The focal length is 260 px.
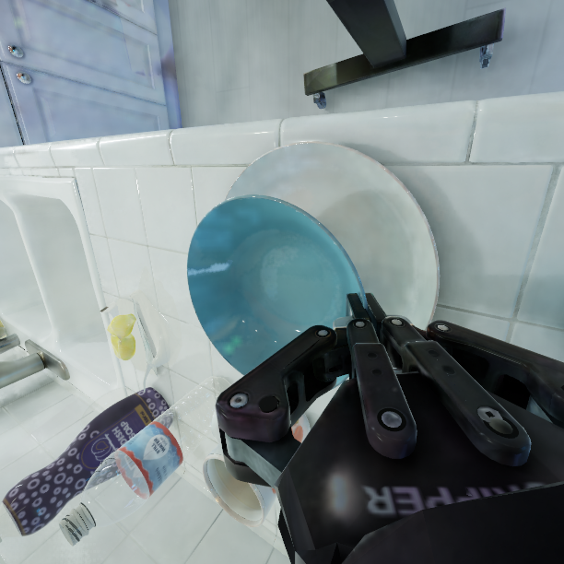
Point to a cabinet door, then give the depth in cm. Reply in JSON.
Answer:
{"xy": [131, 66], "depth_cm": 120.2}

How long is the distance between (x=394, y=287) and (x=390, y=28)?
0.80 metres

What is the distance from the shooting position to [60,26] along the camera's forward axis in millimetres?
991

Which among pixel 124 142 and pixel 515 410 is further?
pixel 124 142

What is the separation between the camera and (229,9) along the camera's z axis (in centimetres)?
112.7

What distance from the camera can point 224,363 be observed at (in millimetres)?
404

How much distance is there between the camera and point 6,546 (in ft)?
1.66

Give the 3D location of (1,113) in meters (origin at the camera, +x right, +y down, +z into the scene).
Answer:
(-0.931, -0.576, 0.940)

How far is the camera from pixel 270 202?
6.13 inches

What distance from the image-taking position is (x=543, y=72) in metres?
0.67

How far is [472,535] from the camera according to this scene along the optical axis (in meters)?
0.03

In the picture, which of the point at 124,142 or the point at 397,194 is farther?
the point at 124,142

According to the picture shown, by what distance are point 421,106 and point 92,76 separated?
1.46 m

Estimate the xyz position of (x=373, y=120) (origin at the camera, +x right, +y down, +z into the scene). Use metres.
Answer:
(0.073, -0.129, 0.192)

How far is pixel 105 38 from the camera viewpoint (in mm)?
1103

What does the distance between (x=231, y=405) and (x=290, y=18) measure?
1446mm

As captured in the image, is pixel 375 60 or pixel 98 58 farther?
pixel 98 58

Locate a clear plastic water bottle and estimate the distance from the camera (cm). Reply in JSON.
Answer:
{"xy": [173, 442], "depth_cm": 32.8}

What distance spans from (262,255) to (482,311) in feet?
0.60
